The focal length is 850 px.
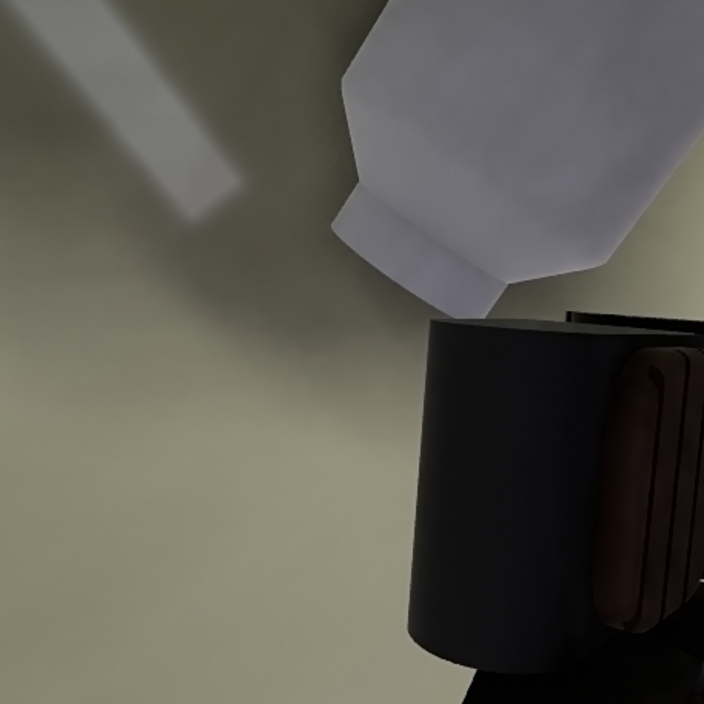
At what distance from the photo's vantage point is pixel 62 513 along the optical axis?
0.484 feet

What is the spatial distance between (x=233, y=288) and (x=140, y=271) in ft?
0.048

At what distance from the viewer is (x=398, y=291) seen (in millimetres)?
149

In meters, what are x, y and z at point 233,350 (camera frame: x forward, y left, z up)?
(0.145, 0.020, 0.000)

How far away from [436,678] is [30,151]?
0.446ft

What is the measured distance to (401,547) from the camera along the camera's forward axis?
17.1 cm

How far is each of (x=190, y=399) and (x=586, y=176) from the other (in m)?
0.078

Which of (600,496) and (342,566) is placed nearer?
(600,496)

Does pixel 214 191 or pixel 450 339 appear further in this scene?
pixel 214 191

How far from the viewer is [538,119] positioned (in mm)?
97

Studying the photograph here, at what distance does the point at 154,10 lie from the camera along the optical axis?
12.3cm

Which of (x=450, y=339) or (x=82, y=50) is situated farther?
(x=82, y=50)

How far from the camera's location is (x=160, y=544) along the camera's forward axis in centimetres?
15.5

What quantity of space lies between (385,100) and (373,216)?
0.016m

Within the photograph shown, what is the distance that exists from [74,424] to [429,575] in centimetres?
10.6

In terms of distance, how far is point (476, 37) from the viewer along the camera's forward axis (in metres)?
0.097

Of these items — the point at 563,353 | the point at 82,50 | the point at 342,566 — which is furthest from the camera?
the point at 342,566

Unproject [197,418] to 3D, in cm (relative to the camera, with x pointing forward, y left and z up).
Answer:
(14.8, 2.6, -1.1)

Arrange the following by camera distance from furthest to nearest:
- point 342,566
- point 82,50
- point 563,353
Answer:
point 342,566
point 82,50
point 563,353

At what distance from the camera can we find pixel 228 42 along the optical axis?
127 mm

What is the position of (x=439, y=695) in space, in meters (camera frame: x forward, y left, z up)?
(0.190, -0.020, -0.078)

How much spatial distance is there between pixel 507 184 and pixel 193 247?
0.058 metres

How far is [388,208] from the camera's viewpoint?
11.2 centimetres
